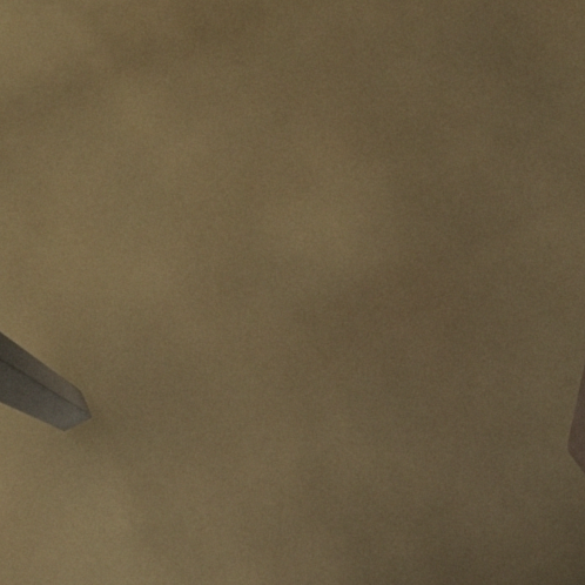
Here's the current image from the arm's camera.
### how far away is the spot at pixel (x=142, y=100) from the camera in this shot
1. 77.1 inches
2. 19.4 inches
3. 38.7 inches
3

### Out of the spot at pixel (x=25, y=377) and the spot at pixel (x=186, y=544), which one is the farther away?
1. the spot at pixel (x=25, y=377)
2. the spot at pixel (x=186, y=544)
2

### How far is the spot at pixel (x=66, y=170) from me, looking through this camera?
1. 57.7 inches
2. 37.0 inches
2

### Can you measure the spot at pixel (x=66, y=170) to the spot at pixel (x=228, y=269)?
1. 6.0 inches
2. 3.3 inches
3. 10.7 inches
3

### From the camera's point of view, is the spot at pixel (x=45, y=348) or the spot at pixel (x=141, y=35) farther away?
1. the spot at pixel (x=141, y=35)
2. the spot at pixel (x=45, y=348)
1

### What's the z-distance of the spot at pixel (x=228, y=269) from the camera?
1. 35.7 inches
2. 3.7 inches
3. 16.7 inches
4. 7.8 inches
1

